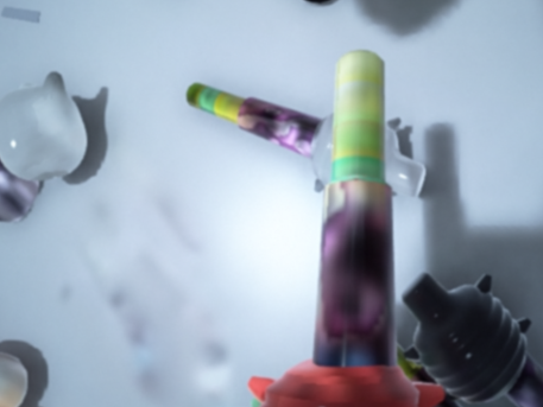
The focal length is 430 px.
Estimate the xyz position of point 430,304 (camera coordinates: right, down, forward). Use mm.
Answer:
(42, 27, 109)

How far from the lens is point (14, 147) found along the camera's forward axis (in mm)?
148

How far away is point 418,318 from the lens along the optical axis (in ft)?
0.369

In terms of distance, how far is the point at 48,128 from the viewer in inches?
5.97

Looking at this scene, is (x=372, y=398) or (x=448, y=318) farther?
(x=448, y=318)

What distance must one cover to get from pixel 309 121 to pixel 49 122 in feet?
0.287

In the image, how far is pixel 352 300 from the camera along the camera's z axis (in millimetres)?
62

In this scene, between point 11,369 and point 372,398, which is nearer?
point 372,398

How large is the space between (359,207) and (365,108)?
1.7cm

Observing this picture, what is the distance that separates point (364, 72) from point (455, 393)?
8.7 cm

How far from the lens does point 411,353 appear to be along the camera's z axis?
116mm

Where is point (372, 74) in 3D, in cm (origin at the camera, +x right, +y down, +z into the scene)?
(1.8, -2.2, 7.1)

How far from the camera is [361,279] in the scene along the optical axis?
0.204ft

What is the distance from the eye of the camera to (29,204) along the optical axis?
177 millimetres

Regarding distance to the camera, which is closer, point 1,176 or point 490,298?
point 490,298

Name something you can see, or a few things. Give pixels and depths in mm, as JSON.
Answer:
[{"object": "white spiky bulb tube", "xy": [265, 116], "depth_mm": 135}, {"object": "black-capped tube", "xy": [454, 322], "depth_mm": 104}]

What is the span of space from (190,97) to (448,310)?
10.6cm

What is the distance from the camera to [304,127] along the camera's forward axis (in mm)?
129
